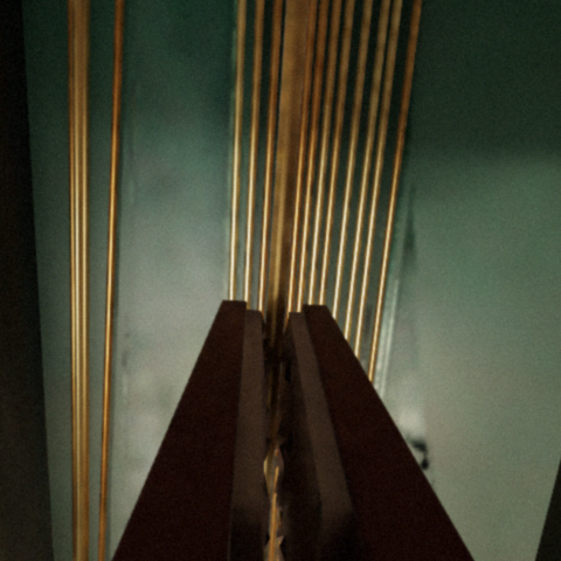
So how far is the spot at pixel [341, 212] from the spot at pixel [327, 545]?
a) 30.8 cm b) 12.9 cm c) 47.6 cm d) 19.9 cm
Answer:
b)
Is the spot at pixel [327, 545] or is the spot at pixel [367, 277] the farther one from the camera?
a) the spot at pixel [367, 277] b) the spot at pixel [327, 545]
Answer:
a)
Pick the farther one: the spot at pixel [359, 217] or the spot at pixel [276, 243].
a) the spot at pixel [359, 217] b) the spot at pixel [276, 243]
Answer:
a)
